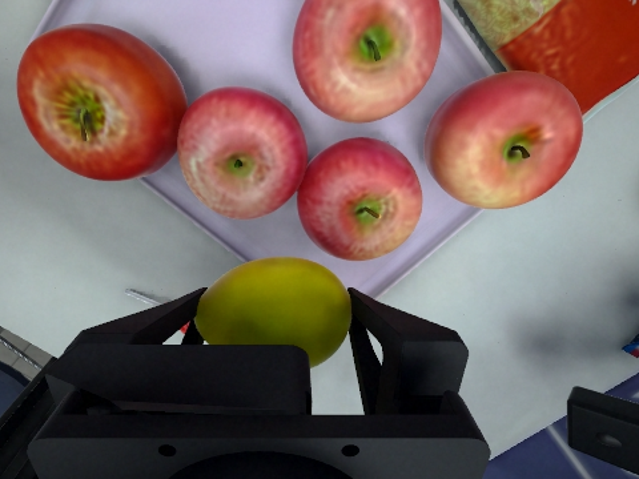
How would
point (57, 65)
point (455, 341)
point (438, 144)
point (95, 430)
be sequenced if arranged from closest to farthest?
1. point (95, 430)
2. point (455, 341)
3. point (57, 65)
4. point (438, 144)

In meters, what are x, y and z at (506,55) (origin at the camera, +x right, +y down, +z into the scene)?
(0.116, -0.116, 0.225)

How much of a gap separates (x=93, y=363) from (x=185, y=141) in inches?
5.11

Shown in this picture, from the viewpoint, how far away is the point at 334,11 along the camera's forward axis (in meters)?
0.162

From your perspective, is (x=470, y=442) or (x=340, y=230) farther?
(x=340, y=230)

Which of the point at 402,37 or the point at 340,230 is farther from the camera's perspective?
the point at 340,230

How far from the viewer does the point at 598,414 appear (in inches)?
9.64

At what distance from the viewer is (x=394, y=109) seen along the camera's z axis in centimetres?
18.8

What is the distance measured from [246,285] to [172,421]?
2.90 inches

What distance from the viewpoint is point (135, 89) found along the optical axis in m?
0.164

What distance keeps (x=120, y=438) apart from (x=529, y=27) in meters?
0.269

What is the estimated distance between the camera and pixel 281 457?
73 mm

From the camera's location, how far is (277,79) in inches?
9.05

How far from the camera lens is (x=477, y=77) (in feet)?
0.784

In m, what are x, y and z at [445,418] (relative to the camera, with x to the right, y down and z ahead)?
(0.028, 0.041, 0.080)

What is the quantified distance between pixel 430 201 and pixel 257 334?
19.1 centimetres

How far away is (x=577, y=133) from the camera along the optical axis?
0.196 meters
